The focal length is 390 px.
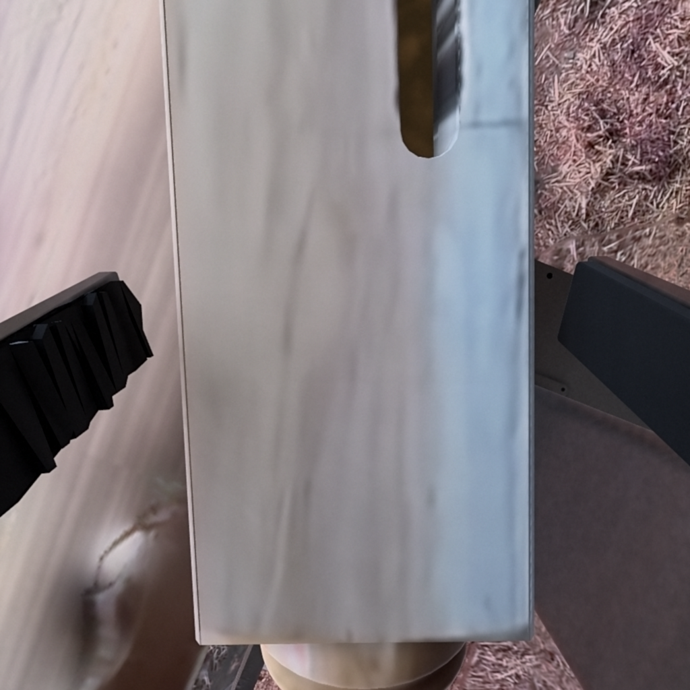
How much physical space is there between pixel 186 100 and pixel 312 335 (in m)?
0.054

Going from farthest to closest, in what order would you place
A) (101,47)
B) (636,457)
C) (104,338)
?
(636,457)
(101,47)
(104,338)

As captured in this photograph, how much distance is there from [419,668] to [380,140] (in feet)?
0.375

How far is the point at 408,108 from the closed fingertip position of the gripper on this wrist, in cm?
5.5

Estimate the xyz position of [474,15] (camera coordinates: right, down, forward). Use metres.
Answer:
(0.025, -0.064, 0.075)

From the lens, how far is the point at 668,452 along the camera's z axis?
0.708ft

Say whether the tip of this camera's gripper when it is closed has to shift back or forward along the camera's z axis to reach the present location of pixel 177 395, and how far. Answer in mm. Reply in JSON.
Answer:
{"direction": "forward", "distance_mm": 62}

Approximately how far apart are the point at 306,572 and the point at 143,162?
0.148m

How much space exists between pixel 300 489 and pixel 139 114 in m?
0.147

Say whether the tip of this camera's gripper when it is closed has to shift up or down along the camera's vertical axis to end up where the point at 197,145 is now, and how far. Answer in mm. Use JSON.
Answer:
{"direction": "up", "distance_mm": 32}

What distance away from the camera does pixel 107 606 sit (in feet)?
0.509

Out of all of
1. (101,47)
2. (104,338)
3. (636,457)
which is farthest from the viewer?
(636,457)

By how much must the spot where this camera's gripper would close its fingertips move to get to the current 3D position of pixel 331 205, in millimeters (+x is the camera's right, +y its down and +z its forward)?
(-4, -20, -9)

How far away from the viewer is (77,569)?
0.154m

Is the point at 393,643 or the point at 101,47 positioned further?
the point at 101,47

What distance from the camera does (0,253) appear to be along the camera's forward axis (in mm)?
147

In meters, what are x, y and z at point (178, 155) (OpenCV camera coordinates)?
(-0.034, -0.038, 0.078)

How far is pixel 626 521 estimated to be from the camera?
0.723 feet

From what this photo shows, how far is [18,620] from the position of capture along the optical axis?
0.512 feet

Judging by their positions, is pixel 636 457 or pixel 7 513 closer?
pixel 7 513

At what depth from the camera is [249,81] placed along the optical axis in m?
0.077

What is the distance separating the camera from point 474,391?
0.080 m

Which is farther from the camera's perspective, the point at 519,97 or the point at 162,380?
the point at 162,380

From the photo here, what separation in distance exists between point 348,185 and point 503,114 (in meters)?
0.034

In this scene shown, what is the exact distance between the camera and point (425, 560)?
0.083 metres

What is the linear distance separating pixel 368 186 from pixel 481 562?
0.270ft

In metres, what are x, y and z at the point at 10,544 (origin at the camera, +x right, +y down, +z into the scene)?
(-0.134, 0.080, 0.154)
